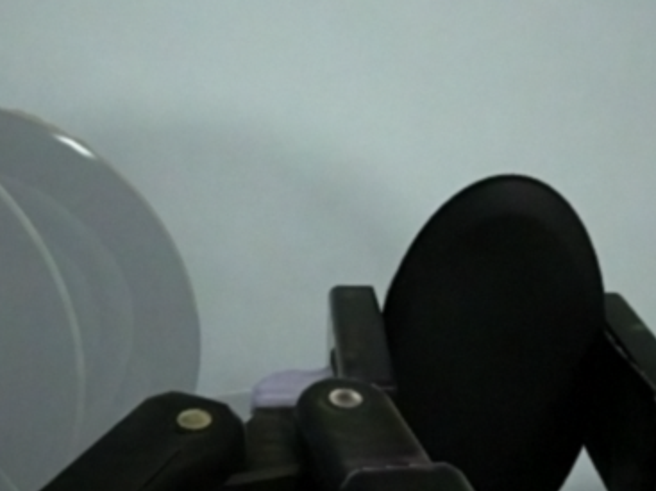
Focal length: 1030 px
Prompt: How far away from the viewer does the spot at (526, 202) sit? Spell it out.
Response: One hundred fifty-one millimetres

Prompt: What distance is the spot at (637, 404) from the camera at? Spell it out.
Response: One hundred forty-four millimetres

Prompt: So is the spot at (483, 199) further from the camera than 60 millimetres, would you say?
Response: Yes

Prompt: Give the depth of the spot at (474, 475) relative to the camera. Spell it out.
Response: One hundred sixty-five millimetres

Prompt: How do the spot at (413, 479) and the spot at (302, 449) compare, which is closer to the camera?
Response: The spot at (413, 479)

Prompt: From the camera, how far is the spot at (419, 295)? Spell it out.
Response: One hundred fifty-four millimetres

